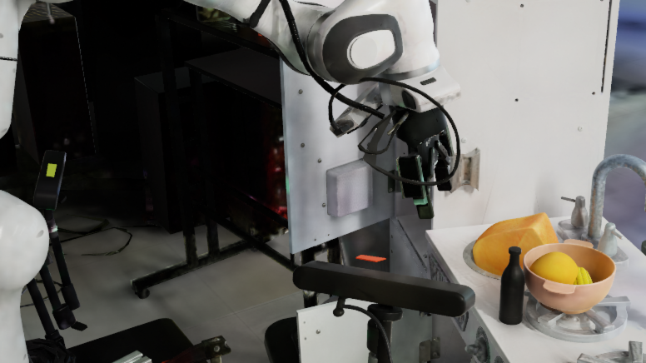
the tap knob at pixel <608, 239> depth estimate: 1.39 metres
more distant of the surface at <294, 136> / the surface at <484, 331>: the surface at <294, 136>
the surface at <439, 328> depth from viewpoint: 1.62 metres
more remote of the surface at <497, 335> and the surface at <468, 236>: the surface at <468, 236>
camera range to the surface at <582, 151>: 1.54 metres
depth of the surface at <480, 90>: 1.47 metres
